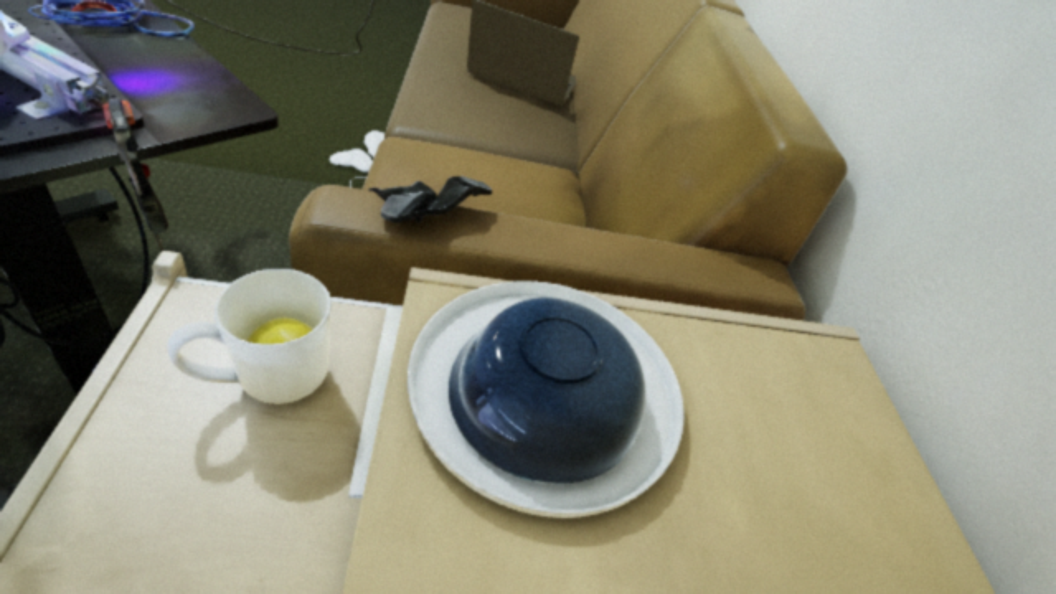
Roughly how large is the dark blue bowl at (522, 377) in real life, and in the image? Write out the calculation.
Physical span ≈ 16.2 cm
Opposite edges: (485, 328), (618, 461)
Span in the image = √((618 - 485)² + (461 - 328)²) = 188 px
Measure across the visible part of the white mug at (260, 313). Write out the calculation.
Physical span ≈ 10.5 cm
Opposite edges: (238, 382), (276, 269)
Span in the image = √((276 - 238)² + (382 - 269)²) = 119 px
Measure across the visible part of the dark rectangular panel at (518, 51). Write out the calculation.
Physical span ≈ 28.5 cm
Opposite edges: (468, 34), (570, 70)
Span in the image = √((570 - 468)² + (70 - 34)²) = 108 px
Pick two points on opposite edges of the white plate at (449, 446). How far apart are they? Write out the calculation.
Physical span ≈ 26.3 cm
Opposite edges: (419, 336), (671, 462)
Span in the image = √((671 - 419)² + (462 - 336)²) = 282 px
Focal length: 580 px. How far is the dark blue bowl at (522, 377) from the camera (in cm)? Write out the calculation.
Depth = focal length · physical span / span in the image = 580 · 16.2 / 188 = 50.0 cm
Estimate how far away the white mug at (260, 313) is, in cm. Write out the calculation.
Depth = focal length · physical span / span in the image = 580 · 10.5 / 119 = 51.2 cm
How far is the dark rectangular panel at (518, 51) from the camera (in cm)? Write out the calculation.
Depth = focal length · physical span / span in the image = 580 · 28.5 / 108 = 153.1 cm
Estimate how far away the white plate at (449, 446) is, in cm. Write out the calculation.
Depth = focal length · physical span / span in the image = 580 · 26.3 / 282 = 54.1 cm
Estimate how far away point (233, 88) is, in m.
0.833
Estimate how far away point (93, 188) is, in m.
1.671
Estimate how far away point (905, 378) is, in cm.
67.0
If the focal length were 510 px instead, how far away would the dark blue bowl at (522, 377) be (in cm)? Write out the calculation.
Depth = focal length · physical span / span in the image = 510 · 16.2 / 188 = 43.9 cm
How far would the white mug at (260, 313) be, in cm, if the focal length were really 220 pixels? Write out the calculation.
Depth = focal length · physical span / span in the image = 220 · 10.5 / 119 = 19.4 cm
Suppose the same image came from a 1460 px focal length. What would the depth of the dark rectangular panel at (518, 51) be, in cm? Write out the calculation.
Depth = focal length · physical span / span in the image = 1460 · 28.5 / 108 = 385.3 cm
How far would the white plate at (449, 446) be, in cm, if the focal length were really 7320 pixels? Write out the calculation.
Depth = focal length · physical span / span in the image = 7320 · 26.3 / 282 = 682.7 cm
